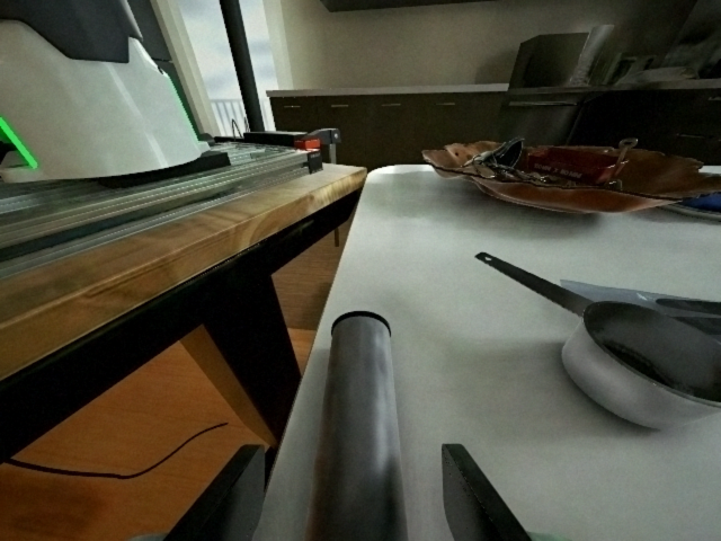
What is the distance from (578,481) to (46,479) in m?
1.226

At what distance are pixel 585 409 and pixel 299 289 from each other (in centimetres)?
126.7

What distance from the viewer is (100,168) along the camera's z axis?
0.215 metres

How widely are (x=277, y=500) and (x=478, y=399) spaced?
98 mm

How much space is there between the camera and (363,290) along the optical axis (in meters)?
0.185

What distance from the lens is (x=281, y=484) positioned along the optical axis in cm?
9.2

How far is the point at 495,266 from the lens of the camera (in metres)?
0.154

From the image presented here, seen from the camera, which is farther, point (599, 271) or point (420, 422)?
point (599, 271)

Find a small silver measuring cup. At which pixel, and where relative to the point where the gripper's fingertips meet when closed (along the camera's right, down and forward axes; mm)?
(669,353), offset (163, -23, 41)

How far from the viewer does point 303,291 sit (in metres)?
1.279

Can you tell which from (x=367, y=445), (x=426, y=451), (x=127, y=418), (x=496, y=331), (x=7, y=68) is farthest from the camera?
(x=127, y=418)

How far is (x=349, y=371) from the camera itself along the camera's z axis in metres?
0.096

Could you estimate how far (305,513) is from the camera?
86 mm

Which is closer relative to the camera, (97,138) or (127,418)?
(97,138)

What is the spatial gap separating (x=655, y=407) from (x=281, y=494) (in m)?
0.157

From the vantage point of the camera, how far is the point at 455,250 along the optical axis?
0.751ft

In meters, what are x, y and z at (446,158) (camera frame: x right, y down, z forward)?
(0.142, -0.184, 0.380)

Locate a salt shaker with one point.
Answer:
[356, 485]

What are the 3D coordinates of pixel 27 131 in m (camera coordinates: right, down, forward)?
(-0.278, -0.116, 0.193)
